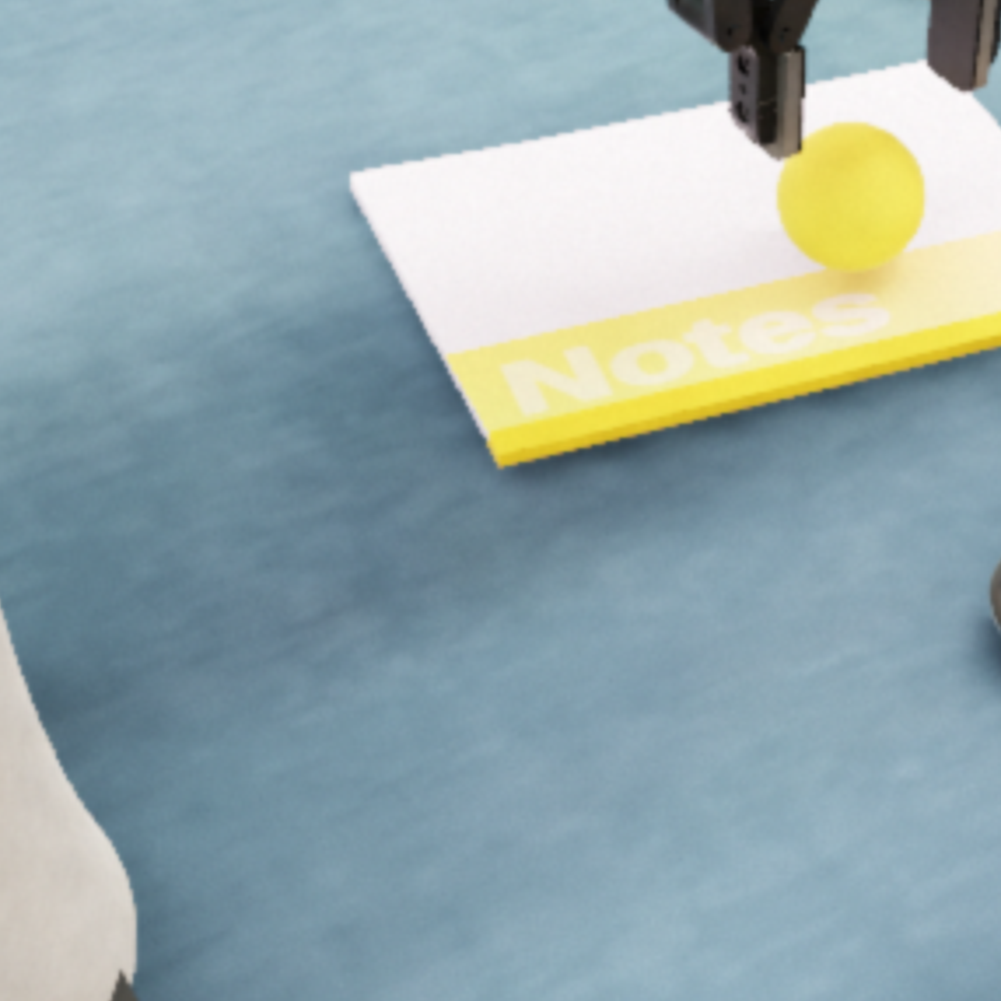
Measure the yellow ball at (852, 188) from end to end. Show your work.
Actual size ~ 4.5 cm
Opposite edges: (852, 122), (852, 273)
Size in the image = 273 - 122 = 151 px
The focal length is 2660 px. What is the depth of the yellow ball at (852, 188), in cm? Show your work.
Distance = focal length * actual size / size in the image = 2660 * 4.5 / 151 = 79.3 cm
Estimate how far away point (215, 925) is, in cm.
61.8
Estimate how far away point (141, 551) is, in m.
0.714
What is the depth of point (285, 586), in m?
0.706
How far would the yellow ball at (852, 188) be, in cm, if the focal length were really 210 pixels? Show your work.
Distance = focal length * actual size / size in the image = 210 * 4.5 / 151 = 6.3 cm
